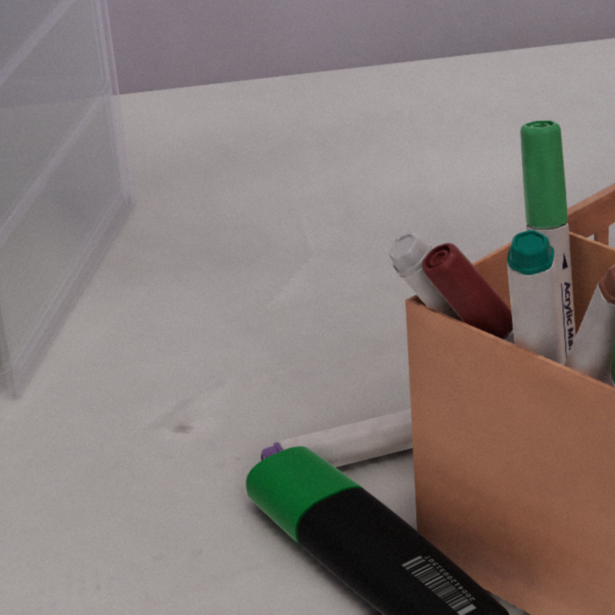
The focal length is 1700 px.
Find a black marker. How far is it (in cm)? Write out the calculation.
Position in the image: (337, 529)
Edge pixels: (372, 605), (427, 540)
Apparent span = sqrt((427 - 372)^2 + (605 - 540)^2) = 85 px
Real span: about 2.6 cm
Distance = focal length * real span / apparent span = 1700 * 2.6 / 85 = 52.0 cm
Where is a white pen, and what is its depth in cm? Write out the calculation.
Position in the image: (539, 340)
Edge pixels: (510, 299), (557, 296)
Apparent span = sqrt((557 - 510)^2 + (299 - 296)^2) = 47 px
Real span: about 1.2 cm
Distance = focal length * real span / apparent span = 1700 * 1.2 / 47 = 43.4 cm
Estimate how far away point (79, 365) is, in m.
0.636
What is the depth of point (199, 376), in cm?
62.6
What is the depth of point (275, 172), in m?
0.780
